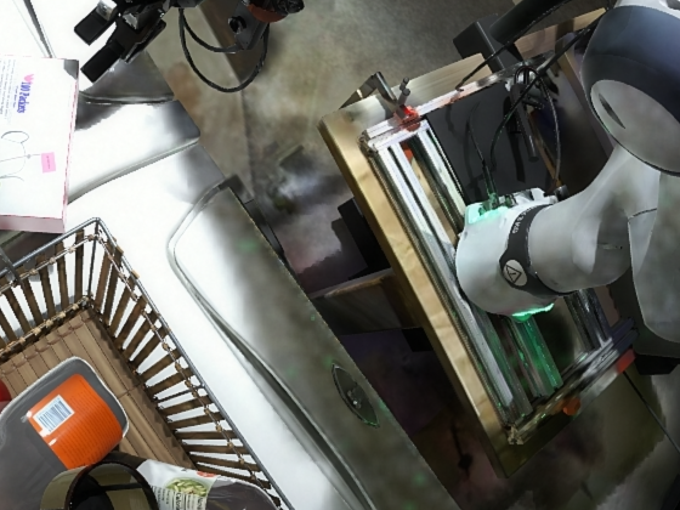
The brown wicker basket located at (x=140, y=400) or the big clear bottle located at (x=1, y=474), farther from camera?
the brown wicker basket
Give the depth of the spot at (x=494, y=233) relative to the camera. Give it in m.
approx. 0.799 m
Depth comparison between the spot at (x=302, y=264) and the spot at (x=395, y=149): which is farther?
the spot at (x=302, y=264)
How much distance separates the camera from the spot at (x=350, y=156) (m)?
approx. 0.871 m
